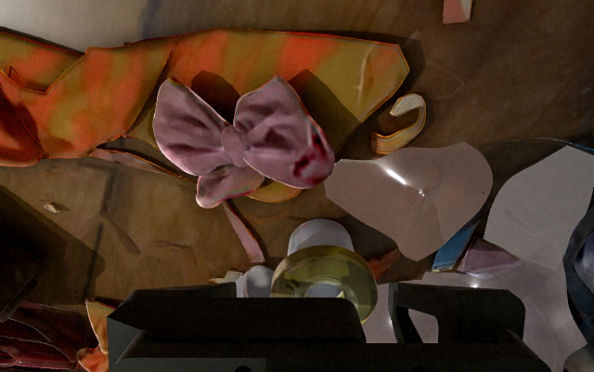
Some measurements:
(1) How much farther forward along the gripper's pointing direction is the curled offcut at (394, 139) than the fingertips?
(A) 1.0 inches (B) 2.0 inches
Solution: (A) 1.0 inches
(2) How much farther forward along the gripper's pointing direction is point (588, 58) than the fingertips?
Solution: 0.7 inches
(3) How much farther forward along the gripper's pointing direction is point (185, 64) than the fingertips?
Solution: 0.6 inches
(4) How much farther forward along the gripper's pointing direction is point (486, 152) than the fingertips?
(A) 3.1 inches (B) 1.4 inches
Solution: (B) 1.4 inches
(5) Sideways move to line up with point (185, 64), please.
(A) 2.5 inches left (B) 2.5 inches right
Solution: (A) 2.5 inches left
(6) Relative to the TCP, is the curled offcut at (394, 139) off to the right?
(A) Yes (B) No
Solution: (A) Yes
(7) The gripper must shift which way to line up with point (486, 152), left or right?
(A) left (B) right
Solution: (B) right
